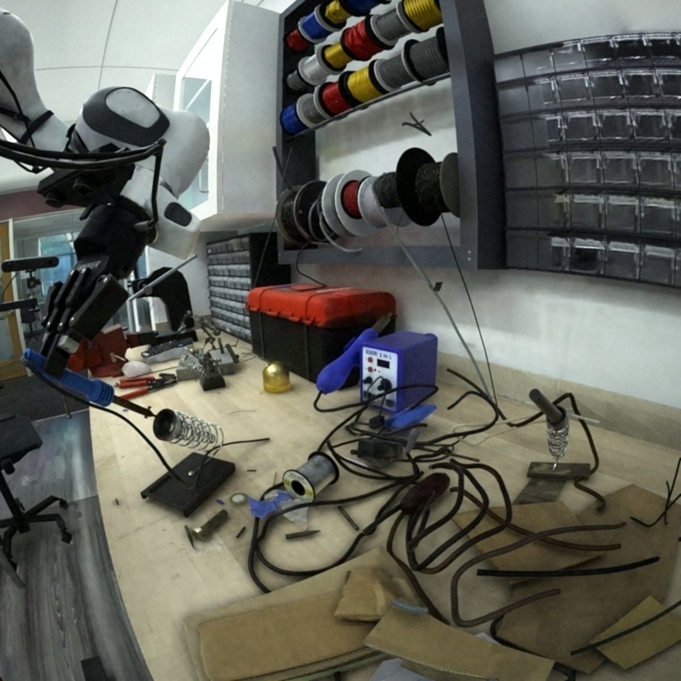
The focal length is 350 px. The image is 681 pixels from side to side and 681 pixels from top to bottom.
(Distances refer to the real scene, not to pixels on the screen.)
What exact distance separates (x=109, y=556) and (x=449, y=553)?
1.664 m

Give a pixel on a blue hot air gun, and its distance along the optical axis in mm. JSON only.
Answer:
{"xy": [343, 366], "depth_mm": 697}

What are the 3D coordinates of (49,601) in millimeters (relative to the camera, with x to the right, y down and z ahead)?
(-1229, 1105, 809)

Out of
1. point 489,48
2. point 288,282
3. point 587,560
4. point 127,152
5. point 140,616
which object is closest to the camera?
point 127,152

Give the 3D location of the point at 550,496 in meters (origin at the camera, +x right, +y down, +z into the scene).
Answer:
(0.286, 0.212, 0.385)

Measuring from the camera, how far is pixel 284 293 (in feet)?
3.007

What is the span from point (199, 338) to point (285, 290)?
600mm

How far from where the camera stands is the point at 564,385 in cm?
59.5

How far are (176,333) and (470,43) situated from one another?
4.260 feet

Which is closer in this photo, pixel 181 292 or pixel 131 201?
pixel 131 201

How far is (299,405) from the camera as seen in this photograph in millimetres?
732

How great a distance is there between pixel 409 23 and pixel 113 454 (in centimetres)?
105.1

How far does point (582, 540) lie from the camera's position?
0.278 m

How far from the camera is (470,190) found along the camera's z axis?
1.766 ft

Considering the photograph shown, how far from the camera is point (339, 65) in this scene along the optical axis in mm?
752

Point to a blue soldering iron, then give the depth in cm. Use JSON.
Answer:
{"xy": [99, 396], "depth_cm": 29.5}

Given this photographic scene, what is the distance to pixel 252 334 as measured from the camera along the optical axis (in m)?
1.091

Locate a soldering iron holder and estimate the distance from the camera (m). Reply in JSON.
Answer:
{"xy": [161, 489], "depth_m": 0.416}

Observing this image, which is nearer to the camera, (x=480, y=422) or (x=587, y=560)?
(x=587, y=560)

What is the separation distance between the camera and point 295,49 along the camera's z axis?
2.844 ft
